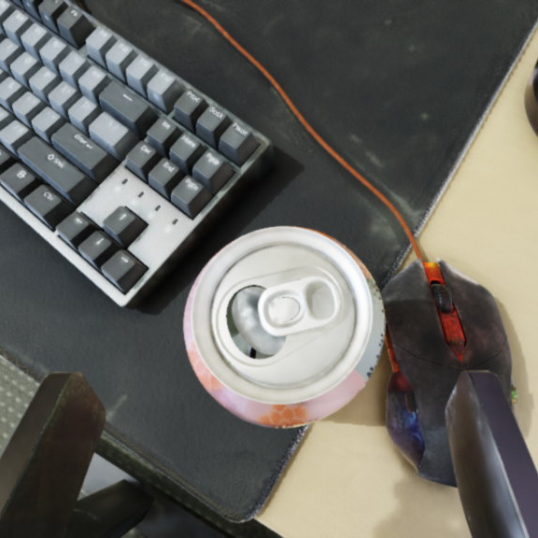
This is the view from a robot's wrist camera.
does the pink can fall within 0.0084 m of gripper tips
Return JSON. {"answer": false}
Which is the shorter reach from the fingertips, the red mouse cable located at (325, 146) or pixel (469, 79)? Return JSON. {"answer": "red mouse cable located at (325, 146)"}
Is the separation between pixel (154, 83) and the tool tip below 0.1 m? Return JSON. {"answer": false}
